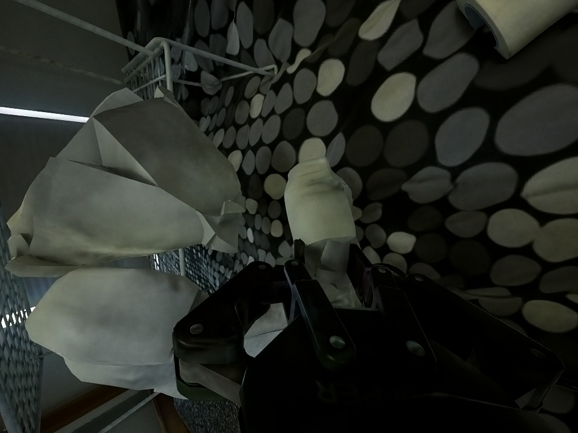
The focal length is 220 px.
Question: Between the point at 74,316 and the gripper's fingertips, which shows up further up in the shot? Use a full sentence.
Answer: The gripper's fingertips are further up in the shot.

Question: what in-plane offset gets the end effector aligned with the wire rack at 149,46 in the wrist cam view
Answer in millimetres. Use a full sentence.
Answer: Getting the TCP in line with the wire rack at 149,46 takes 200mm left and 200mm up.

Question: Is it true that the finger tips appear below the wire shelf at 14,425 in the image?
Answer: No.

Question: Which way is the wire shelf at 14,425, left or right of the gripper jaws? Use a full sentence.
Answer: From the hand's current position, the wire shelf at 14,425 is to the left.

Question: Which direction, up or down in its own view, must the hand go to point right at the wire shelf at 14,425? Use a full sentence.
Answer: To line up on the wire shelf at 14,425, the camera view shows the gripper should go down.

